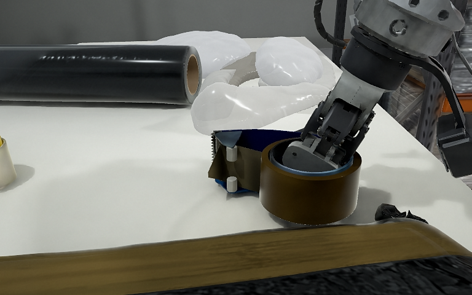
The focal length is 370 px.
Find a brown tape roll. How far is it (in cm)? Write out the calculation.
Position in the image: (296, 187)
Edge pixels: (260, 176), (358, 187)
Apparent size = √((358 - 260)² + (187 - 176)²) = 99 px
Actual size ≈ 8.9 cm
Distance from the camera = focal length × actual size / apparent size = 370 × 8.9 / 99 = 33.3 cm
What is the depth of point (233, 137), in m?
0.387
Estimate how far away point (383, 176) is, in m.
0.427
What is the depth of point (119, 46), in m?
0.664
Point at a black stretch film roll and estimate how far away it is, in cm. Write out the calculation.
Position in the image: (131, 76)
Edge pixels: (100, 101), (101, 44)
Apparent size = √((101 - 100)² + (101 - 44)²) = 57 px
Actual size ≈ 10.4 cm
Distance from the camera = focal length × actual size / apparent size = 370 × 10.4 / 57 = 67.5 cm
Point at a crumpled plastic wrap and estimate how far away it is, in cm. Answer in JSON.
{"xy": [292, 83], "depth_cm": 68.7}
